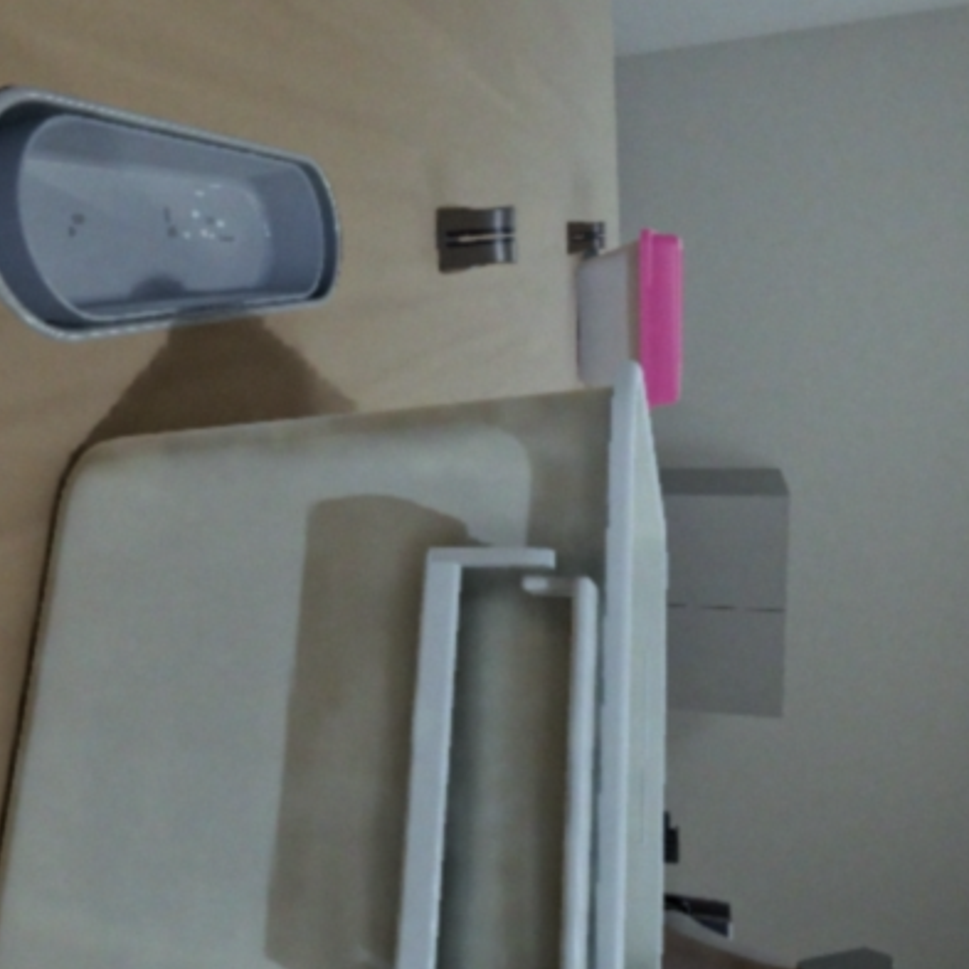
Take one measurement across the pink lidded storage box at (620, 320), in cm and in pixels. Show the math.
Real size ≈ 14.0 cm
Opposite edges: (576, 320), (679, 320)
Size in the image = 679 - 576 = 103 px
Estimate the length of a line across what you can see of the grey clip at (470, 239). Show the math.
Real size ≈ 5.0 cm
Opposite edges: (436, 240), (514, 238)
Size in the image = sqrt((514 - 436)^2 + (240 - 238)^2) = 78 px
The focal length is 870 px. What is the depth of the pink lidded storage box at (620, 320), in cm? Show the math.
Distance = focal length * real size / size in the image = 870 * 14.0 / 103 = 118.3 cm
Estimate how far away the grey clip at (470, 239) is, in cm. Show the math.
Distance = focal length * real size / size in the image = 870 * 5.0 / 78 = 55.8 cm
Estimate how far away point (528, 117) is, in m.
0.881
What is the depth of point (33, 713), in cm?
20.9
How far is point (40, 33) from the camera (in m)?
0.220
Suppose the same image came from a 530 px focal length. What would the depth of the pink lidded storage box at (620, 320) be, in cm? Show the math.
Distance = focal length * real size / size in the image = 530 * 14.0 / 103 = 72.0 cm
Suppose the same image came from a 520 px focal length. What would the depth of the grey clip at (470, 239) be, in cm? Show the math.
Distance = focal length * real size / size in the image = 520 * 5.0 / 78 = 33.3 cm
